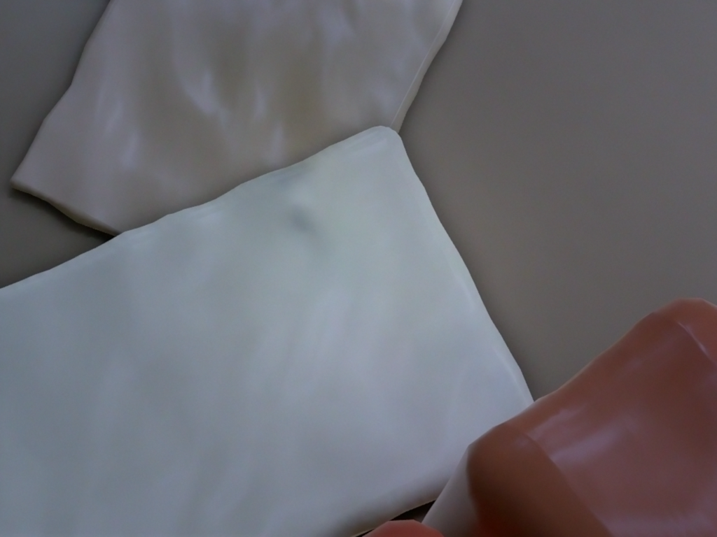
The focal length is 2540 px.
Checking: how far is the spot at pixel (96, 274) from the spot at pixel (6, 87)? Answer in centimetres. 5.2 cm
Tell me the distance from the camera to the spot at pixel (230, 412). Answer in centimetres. 51.6 cm
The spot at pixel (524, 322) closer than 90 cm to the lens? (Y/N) Y
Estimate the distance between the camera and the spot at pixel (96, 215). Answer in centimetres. 53.4 cm
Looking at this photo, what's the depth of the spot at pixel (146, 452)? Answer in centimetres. 51.1 cm
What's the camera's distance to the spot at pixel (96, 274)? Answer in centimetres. 52.2 cm
